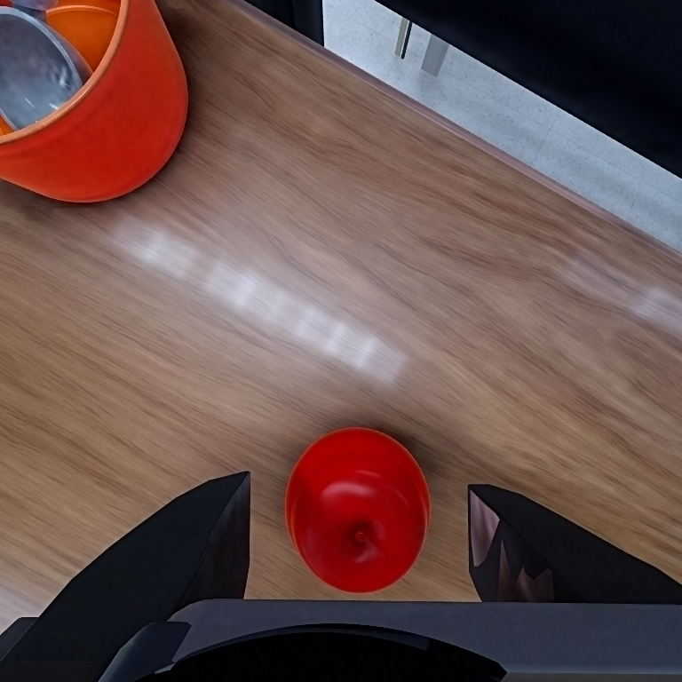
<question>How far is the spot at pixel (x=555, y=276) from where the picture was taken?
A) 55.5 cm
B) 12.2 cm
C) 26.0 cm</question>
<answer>B</answer>
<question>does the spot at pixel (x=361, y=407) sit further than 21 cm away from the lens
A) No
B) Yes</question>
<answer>A</answer>
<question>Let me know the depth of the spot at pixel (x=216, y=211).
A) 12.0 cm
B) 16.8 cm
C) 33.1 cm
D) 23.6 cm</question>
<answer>A</answer>
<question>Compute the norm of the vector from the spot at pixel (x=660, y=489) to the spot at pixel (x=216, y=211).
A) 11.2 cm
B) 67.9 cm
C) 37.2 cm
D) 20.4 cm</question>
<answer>D</answer>
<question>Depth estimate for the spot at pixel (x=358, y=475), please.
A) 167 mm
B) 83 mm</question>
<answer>B</answer>
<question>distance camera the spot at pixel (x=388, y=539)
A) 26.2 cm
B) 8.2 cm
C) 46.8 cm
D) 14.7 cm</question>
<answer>B</answer>
